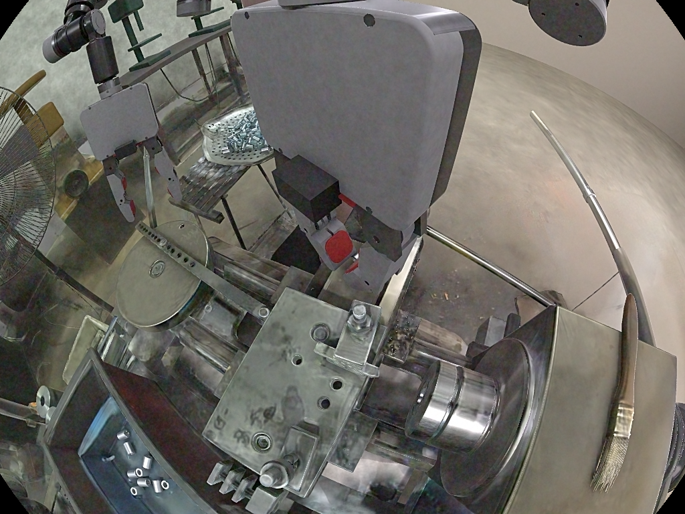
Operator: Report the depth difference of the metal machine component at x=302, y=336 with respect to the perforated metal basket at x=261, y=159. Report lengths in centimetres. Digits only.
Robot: -47.0
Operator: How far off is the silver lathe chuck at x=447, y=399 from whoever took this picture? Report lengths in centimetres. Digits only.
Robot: 17.0
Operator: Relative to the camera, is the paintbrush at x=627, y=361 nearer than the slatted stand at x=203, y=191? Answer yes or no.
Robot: yes
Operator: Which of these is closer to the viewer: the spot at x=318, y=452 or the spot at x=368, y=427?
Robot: spot at x=318, y=452
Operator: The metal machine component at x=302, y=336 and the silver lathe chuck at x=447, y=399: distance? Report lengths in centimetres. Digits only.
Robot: 14.4
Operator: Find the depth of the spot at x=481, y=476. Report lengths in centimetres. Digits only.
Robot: 12.6
